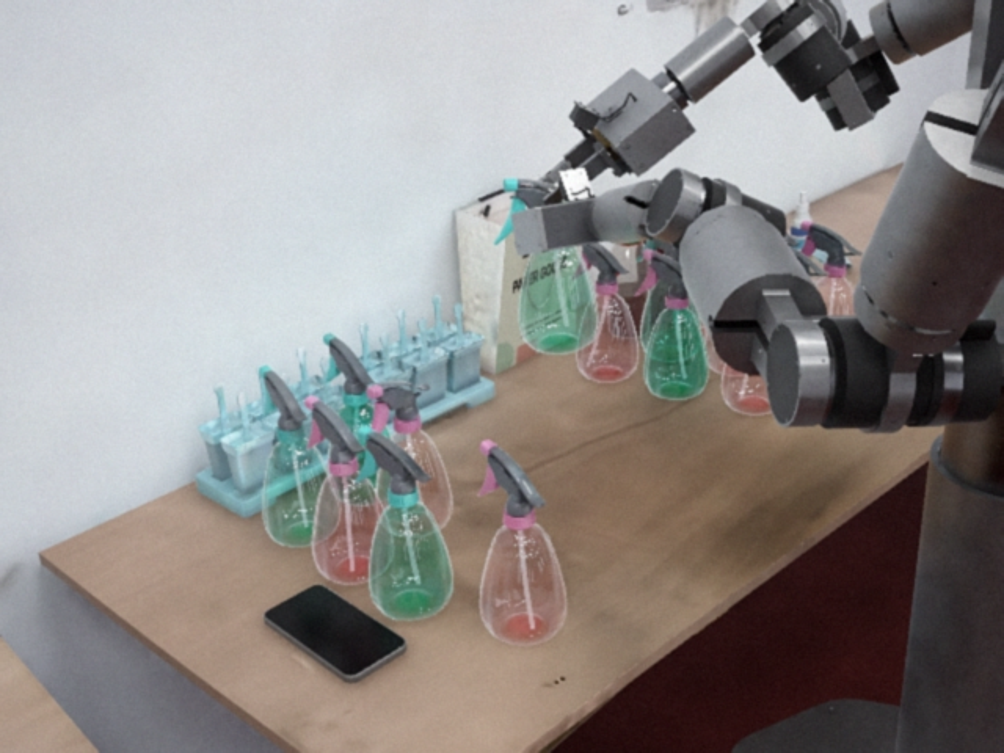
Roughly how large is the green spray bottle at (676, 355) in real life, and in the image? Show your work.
Real span ≈ 12.3 cm
Edge pixels: (676, 309), (676, 400)
Span in the image = 400 - 309 = 91 px
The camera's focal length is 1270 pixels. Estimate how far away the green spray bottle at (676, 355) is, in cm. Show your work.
Depth = focal length · real span / span in the image = 1270 · 12.3 / 91 = 171.7 cm
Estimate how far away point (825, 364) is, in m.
0.84
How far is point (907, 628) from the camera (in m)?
2.44
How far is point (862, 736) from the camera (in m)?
1.66
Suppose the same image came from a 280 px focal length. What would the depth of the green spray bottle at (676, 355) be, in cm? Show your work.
Depth = focal length · real span / span in the image = 280 · 12.3 / 91 = 37.8 cm
